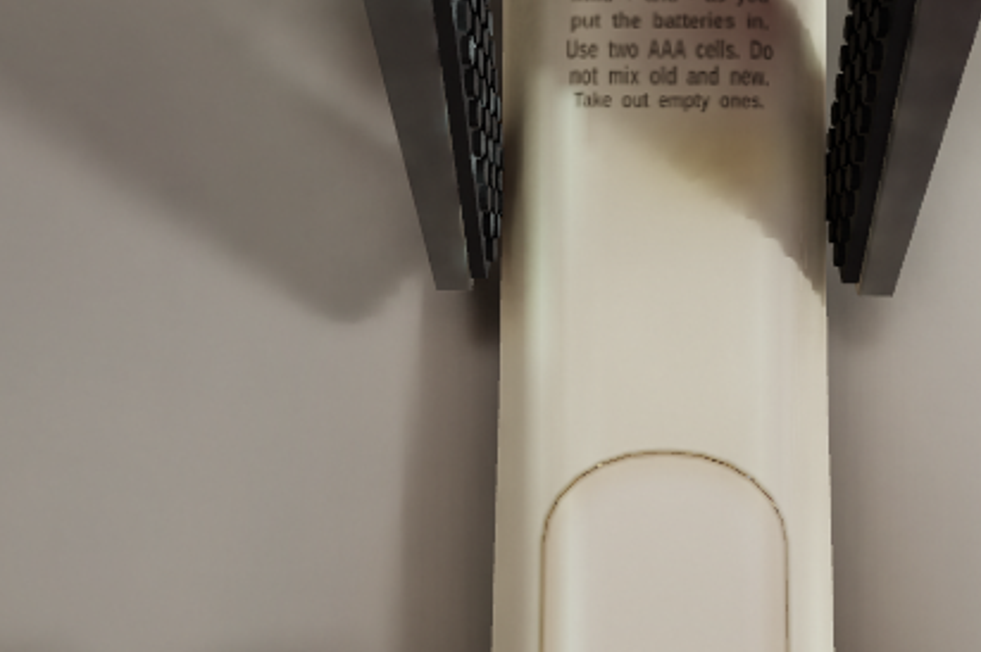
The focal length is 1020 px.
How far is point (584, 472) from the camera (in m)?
0.124
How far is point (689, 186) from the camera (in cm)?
13.1
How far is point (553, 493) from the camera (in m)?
0.125
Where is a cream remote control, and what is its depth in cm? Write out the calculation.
Pixel: (615, 72)
Edge pixels: (500, 405), (828, 405)
Apparent span = 828 - 500 = 328 px
Real span ≈ 4.2 cm
Distance = focal length × real span / apparent span = 1020 × 4.2 / 328 = 13.1 cm
